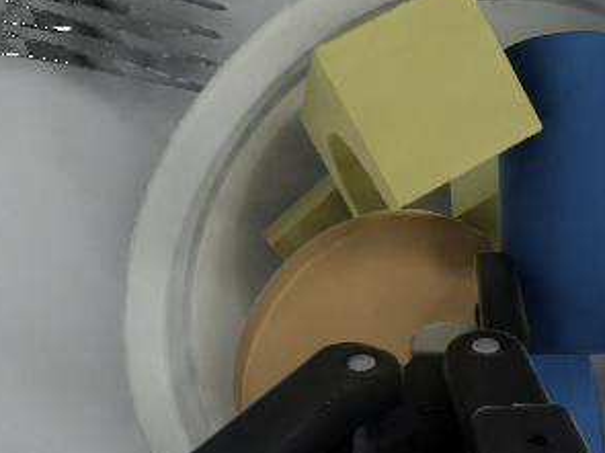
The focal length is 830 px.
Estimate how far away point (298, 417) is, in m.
0.106
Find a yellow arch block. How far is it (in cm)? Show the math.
Pixel: (425, 128)
Endpoints: (368, 20), (451, 180)
Apparent span = sqrt((451 - 368)^2 + (180 - 20)^2) = 180 px
Physical span ≈ 3.0 cm
Depth = focal length * physical span / apparent span = 830 * 3.0 / 180 = 13.8 cm
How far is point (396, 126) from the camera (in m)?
0.140
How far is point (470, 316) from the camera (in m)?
0.196
